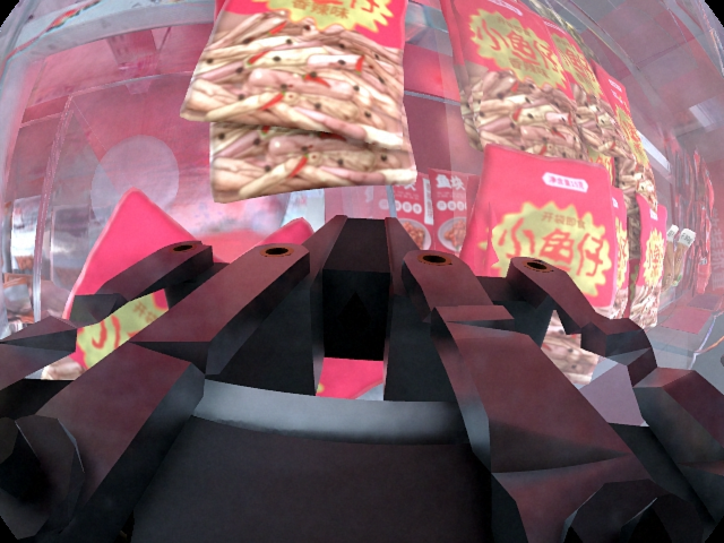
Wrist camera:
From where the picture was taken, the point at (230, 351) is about 0.028 m away.
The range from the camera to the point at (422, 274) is 0.042 m.
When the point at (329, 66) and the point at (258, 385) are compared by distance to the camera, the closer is the point at (258, 385).
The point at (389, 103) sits 0.098 m from the camera.
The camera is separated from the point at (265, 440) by 0.020 m.
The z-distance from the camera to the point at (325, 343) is 0.065 m.
